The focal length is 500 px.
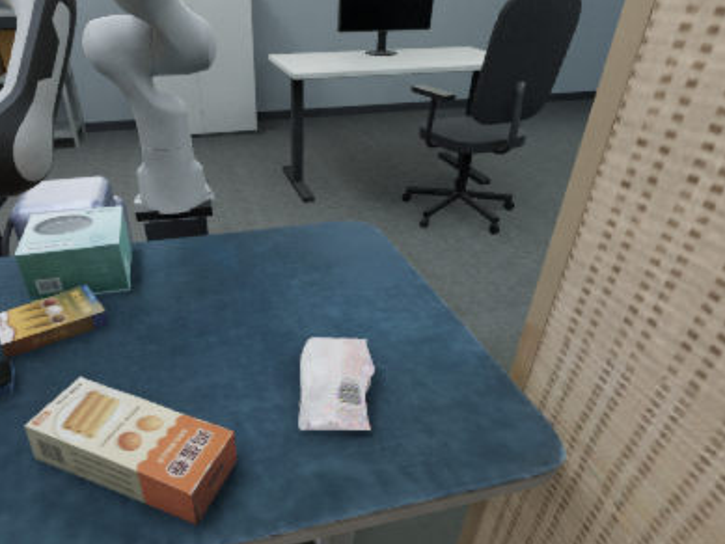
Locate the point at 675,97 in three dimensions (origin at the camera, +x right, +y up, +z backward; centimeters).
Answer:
(27.4, 15.4, -50.7)

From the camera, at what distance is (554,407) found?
0.705 metres

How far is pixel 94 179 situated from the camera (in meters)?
1.192

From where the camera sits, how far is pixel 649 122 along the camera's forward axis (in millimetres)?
533

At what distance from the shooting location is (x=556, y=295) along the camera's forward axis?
2.222 feet

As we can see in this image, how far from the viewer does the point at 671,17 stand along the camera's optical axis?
502 mm

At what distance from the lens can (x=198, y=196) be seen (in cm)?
111.6

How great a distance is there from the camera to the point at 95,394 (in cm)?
54.7

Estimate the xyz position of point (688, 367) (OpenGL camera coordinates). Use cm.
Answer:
(30.2, -9.7, -52.2)

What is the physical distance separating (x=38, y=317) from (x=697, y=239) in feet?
2.727

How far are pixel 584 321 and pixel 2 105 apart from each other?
2.276 feet

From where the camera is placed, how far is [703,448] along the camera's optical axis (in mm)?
516

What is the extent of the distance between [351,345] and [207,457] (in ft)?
0.878

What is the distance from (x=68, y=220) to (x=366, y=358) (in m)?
0.601
